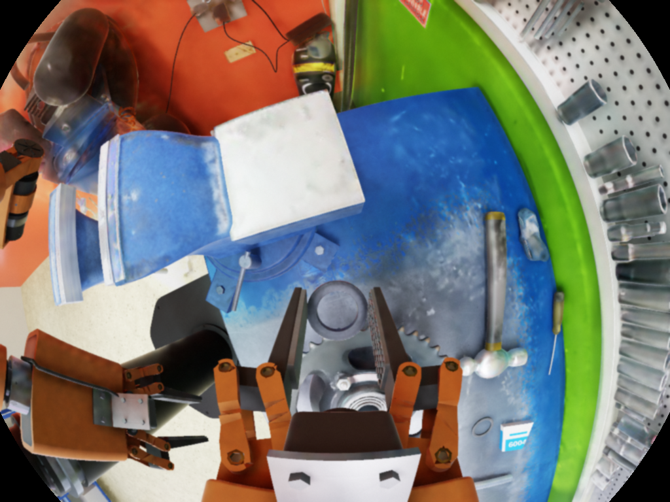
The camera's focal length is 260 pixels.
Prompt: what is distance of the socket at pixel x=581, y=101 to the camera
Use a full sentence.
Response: The socket at pixel x=581, y=101 lies at roughly 12.3 cm from the camera.

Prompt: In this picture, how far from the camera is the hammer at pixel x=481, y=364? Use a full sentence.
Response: The range from the camera to the hammer at pixel x=481, y=364 is 27.2 cm.

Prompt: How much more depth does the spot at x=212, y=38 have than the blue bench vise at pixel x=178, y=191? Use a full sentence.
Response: The depth gap between the blue bench vise at pixel x=178, y=191 and the farther spot at x=212, y=38 is 41.8 cm.

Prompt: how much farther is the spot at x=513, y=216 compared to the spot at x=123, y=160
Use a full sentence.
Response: Seen from the camera, the spot at x=513, y=216 lies further off than the spot at x=123, y=160 by about 15.9 cm.

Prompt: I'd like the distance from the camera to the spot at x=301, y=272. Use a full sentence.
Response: Seen from the camera, the spot at x=301, y=272 lies at a depth of 31.4 cm.

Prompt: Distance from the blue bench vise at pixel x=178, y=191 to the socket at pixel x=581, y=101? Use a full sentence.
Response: The actual distance between the socket at pixel x=581, y=101 and the blue bench vise at pixel x=178, y=191 is close to 34.9 cm.

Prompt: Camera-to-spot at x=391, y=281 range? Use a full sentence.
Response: The image puts the spot at x=391, y=281 at a depth of 30.8 cm.

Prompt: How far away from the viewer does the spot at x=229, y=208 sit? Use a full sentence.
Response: From the viewpoint of this photo, the spot at x=229, y=208 is 18.2 cm away.

